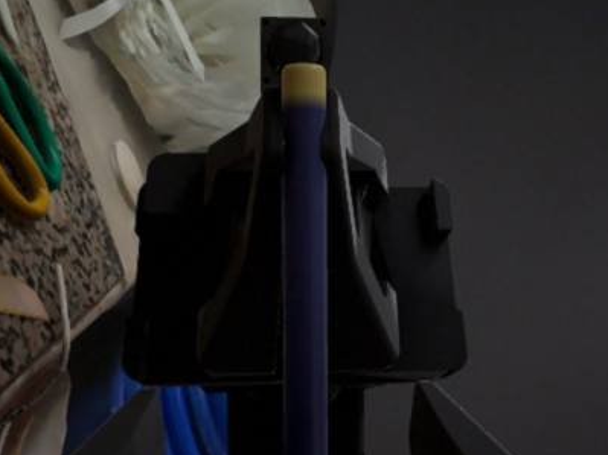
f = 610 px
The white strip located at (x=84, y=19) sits 23.6 inches from the camera.
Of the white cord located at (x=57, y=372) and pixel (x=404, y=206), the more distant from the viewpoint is the white cord located at (x=57, y=372).
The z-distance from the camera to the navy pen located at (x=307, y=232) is 4.3 inches.
